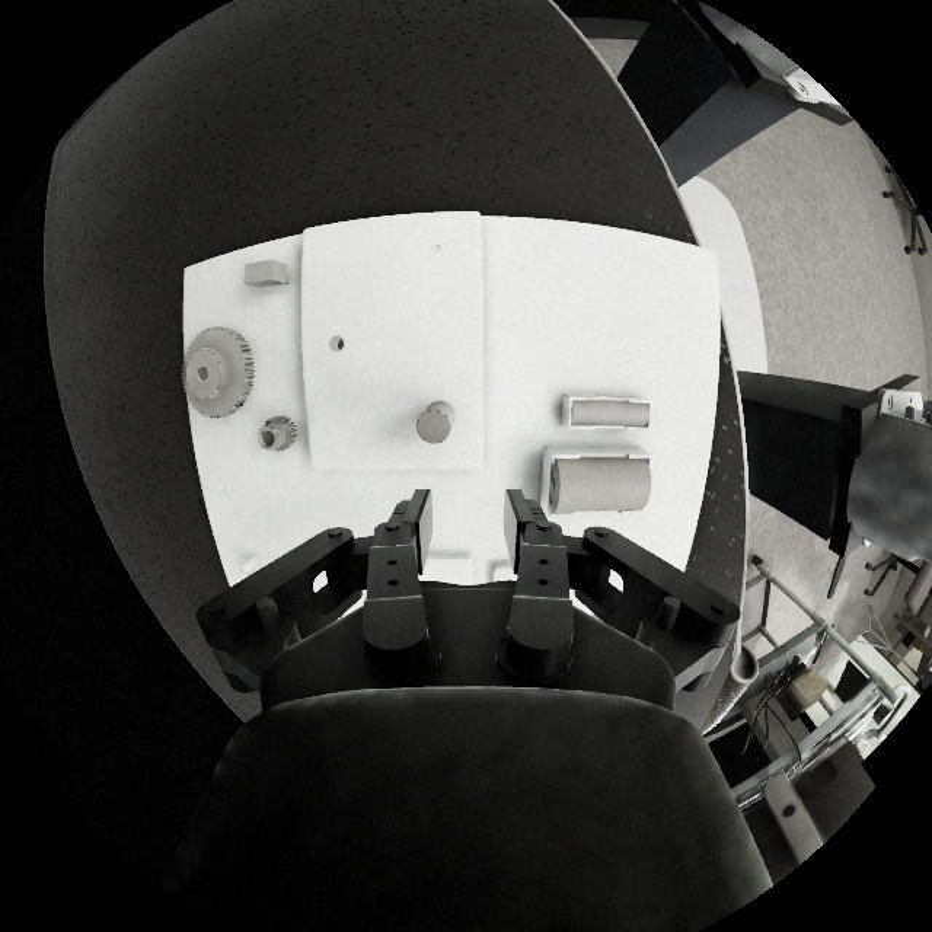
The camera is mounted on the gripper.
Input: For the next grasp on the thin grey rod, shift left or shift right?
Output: Right.
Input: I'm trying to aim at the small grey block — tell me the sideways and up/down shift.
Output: Left: 11.1 centimetres / up: 12.2 centimetres.
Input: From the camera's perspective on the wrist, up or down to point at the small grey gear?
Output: Up.
